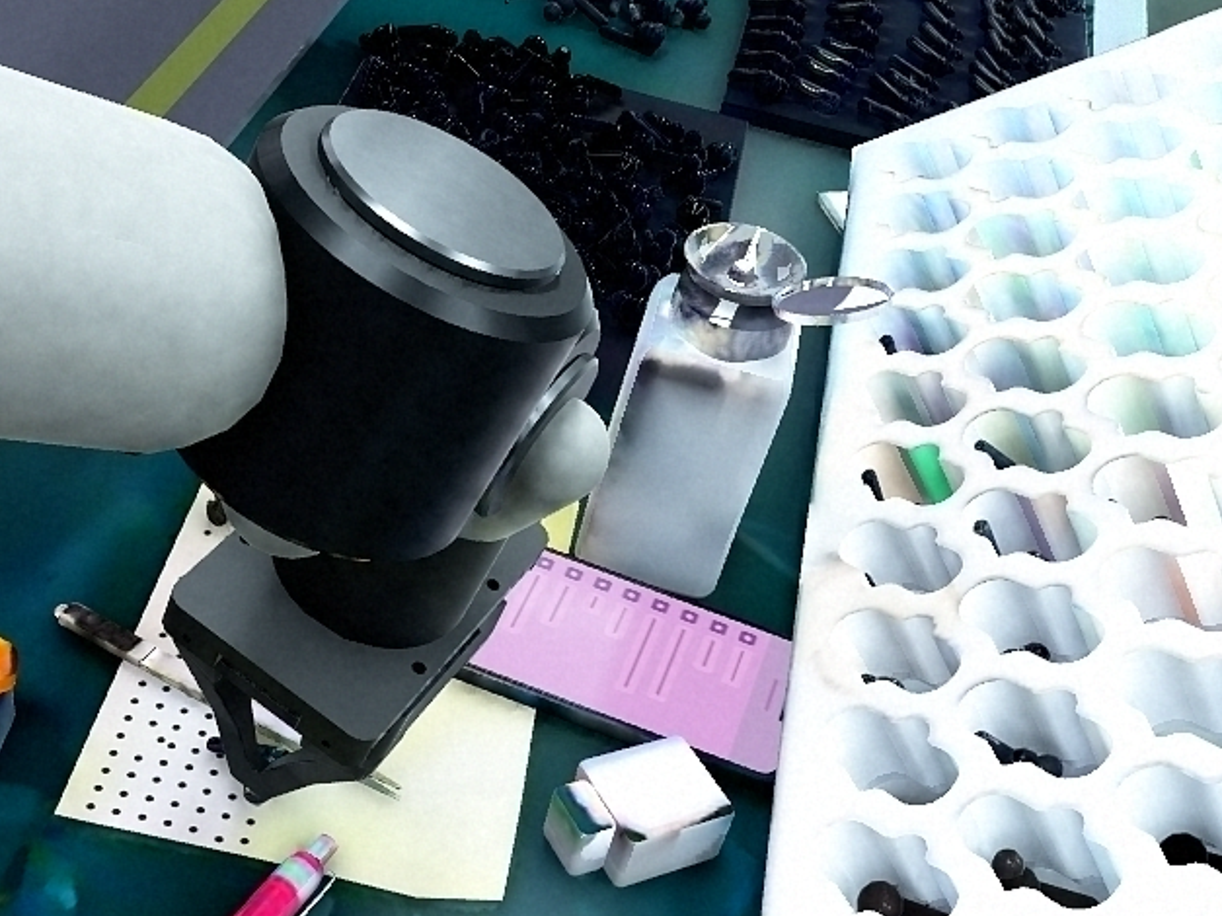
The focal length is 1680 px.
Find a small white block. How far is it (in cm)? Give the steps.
Location: (655, 792)
Opposite edges: (547, 841), (717, 787)
Size in the image = √((717 − 547)² + (841 − 787)²) = 178 px
True size ≈ 5.9 cm
Distance = focal length × true size ÷ size in the image = 1680 × 5.9 ÷ 178 = 55.7 cm
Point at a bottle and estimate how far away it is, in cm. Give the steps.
Location: (714, 398)
Opposite edges: (603, 566), (799, 253)
Size in the image = √((799 − 603)² + (566 − 253)²) = 369 px
True size ≈ 13.6 cm
Distance = focal length × true size ÷ size in the image = 1680 × 13.6 ÷ 369 = 61.9 cm
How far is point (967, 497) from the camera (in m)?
0.605
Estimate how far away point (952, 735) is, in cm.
52.6
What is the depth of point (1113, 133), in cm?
74.7
